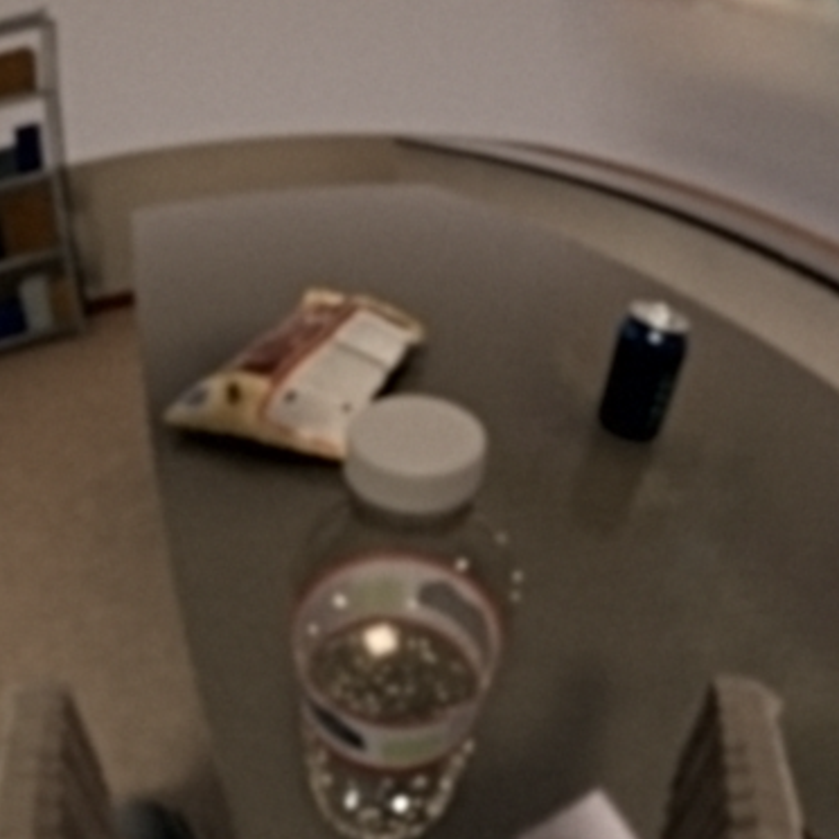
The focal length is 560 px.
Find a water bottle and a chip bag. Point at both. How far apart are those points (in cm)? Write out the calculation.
Water bottle: at (411, 625), depth ≈ 11.6 cm
Chip bag: at (267, 395), depth ≈ 43.9 cm
Offset in the image plane ≈ 14.6 cm
Depth offset = 43.9 - 11.6 = 32.3 cm
Total distance = sqrt(offset in the image plane^2 + depth offset^2) = sqrt(14.6^2 + 32.3^2) = 35.4 cm
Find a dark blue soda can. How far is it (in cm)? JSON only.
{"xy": [652, 334], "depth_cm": 41.5}
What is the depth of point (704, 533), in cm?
39.4
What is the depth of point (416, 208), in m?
1.316
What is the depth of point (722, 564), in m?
0.367
